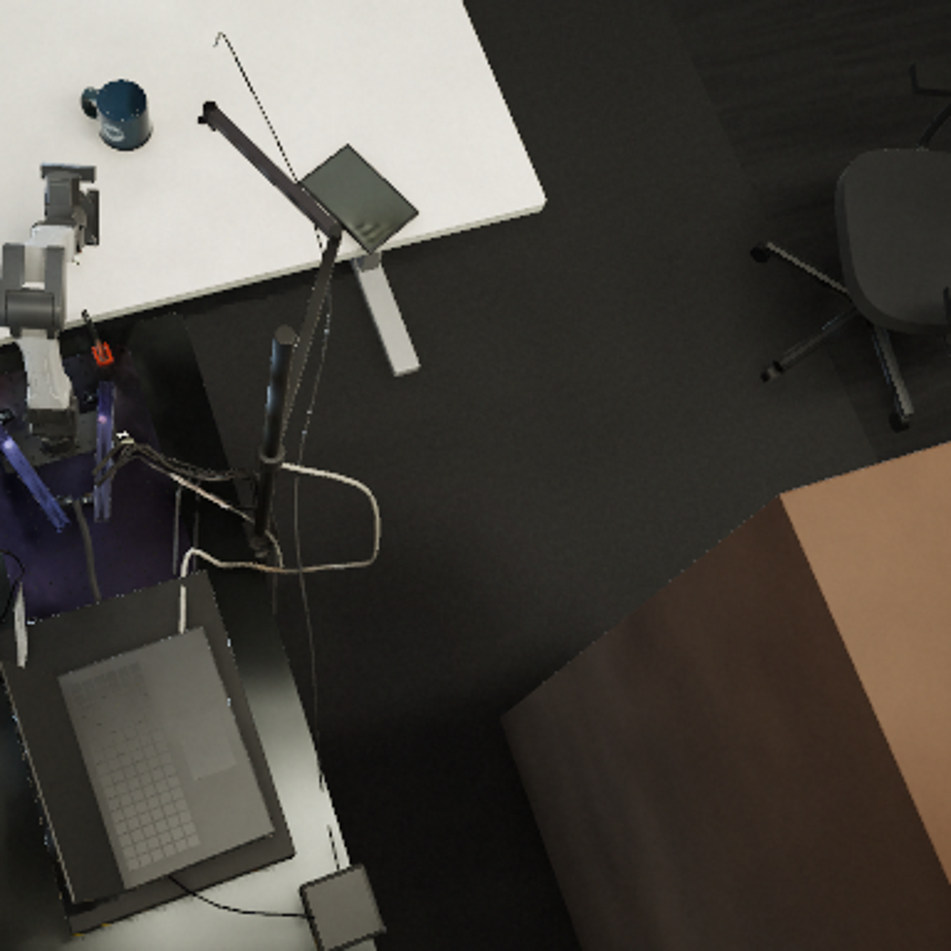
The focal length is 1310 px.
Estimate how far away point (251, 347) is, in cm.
333.5
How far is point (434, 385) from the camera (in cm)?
336.7
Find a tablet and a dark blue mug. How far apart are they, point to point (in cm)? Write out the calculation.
Tablet: at (345, 189), depth ≈ 253.7 cm
Dark blue mug: at (115, 107), depth ≈ 244.5 cm
Gap across the image ≈ 44.7 cm
Depth gap = 253.7 - 244.5 = 9.2 cm
Straight-line distance = √(gap across the image² + depth gap²) = √(44.7² + 9.2²) = 45.6 cm
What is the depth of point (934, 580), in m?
1.497
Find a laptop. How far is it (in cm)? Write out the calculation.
Pixel: (125, 801)
Opposite edges: (109, 658), (175, 873)
Apparent size = √((175 - 109)² + (873 - 658)²) = 225 px
Physical size ≈ 34.8 cm
Distance = focal length × physical size / apparent size = 1310 × 34.8 / 225 = 202.6 cm
